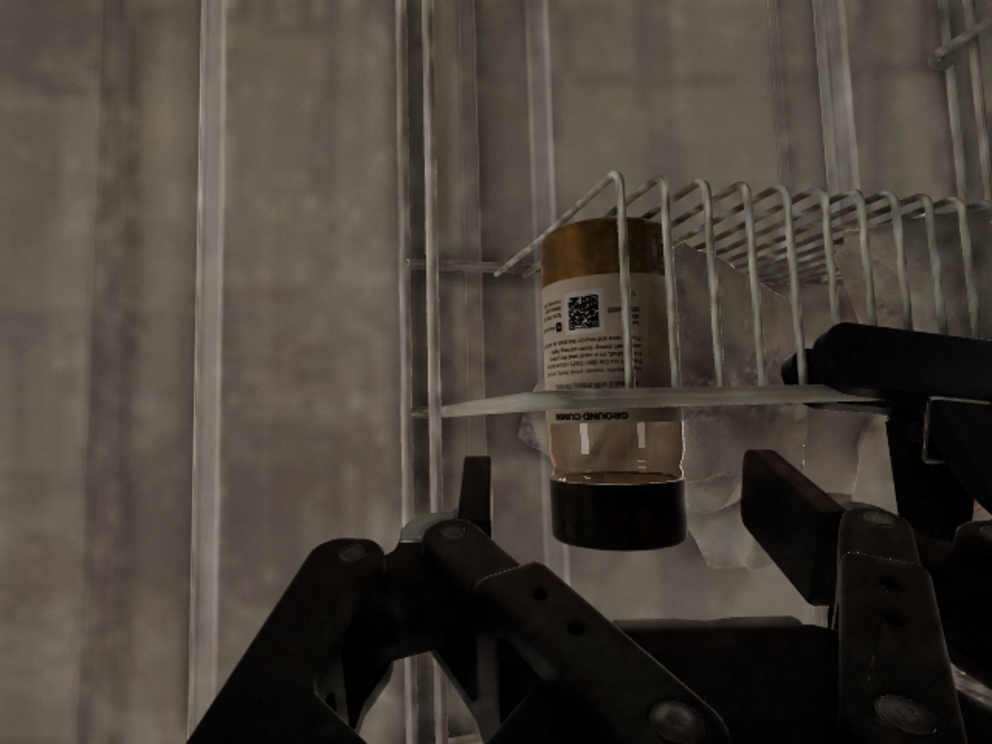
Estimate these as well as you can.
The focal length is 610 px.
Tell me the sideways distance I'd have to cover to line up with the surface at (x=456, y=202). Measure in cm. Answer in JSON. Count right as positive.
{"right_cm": -4.9}
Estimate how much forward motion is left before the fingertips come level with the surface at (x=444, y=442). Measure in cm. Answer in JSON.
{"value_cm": 8.8}
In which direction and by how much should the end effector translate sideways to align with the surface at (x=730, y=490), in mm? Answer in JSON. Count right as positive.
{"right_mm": 66}
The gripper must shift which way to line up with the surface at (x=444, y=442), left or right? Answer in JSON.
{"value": "left"}
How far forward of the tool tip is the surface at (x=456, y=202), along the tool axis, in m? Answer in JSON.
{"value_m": 0.127}
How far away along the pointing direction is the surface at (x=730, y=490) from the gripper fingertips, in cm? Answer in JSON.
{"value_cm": 7.3}
